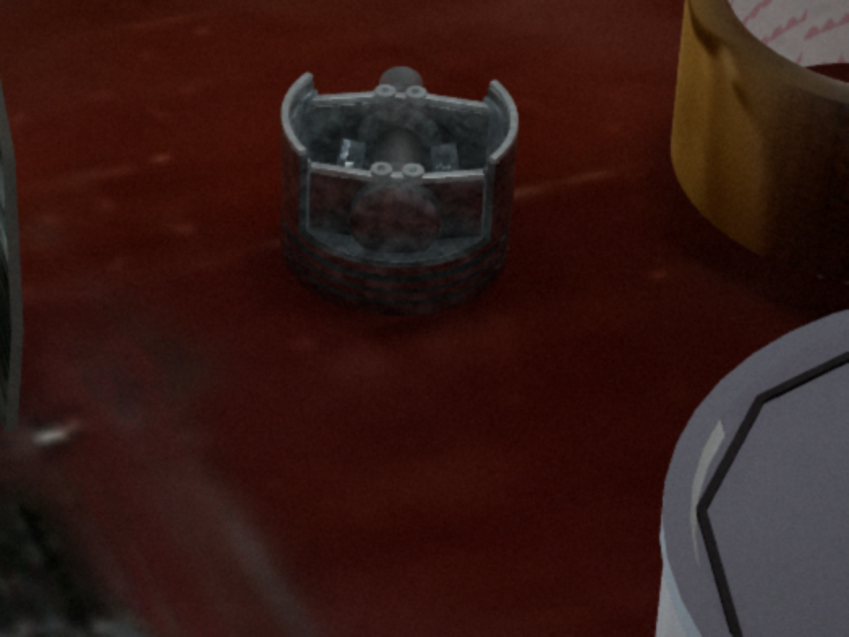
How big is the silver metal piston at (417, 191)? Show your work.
True span ~ 4.9 cm
Edges: (280, 191), (513, 191)
Apparent span = 513 - 280 = 233 px
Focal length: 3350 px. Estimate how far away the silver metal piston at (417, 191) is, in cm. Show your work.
Distance from the camera = focal length * true span / apparent span = 3350 * 4.9 / 233 = 70.5 cm
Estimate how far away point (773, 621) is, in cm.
46.6
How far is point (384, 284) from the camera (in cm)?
70.0
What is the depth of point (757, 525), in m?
0.482
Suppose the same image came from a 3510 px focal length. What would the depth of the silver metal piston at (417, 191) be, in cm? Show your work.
Distance from the camera = focal length * true span / apparent span = 3510 * 4.9 / 233 = 73.8 cm
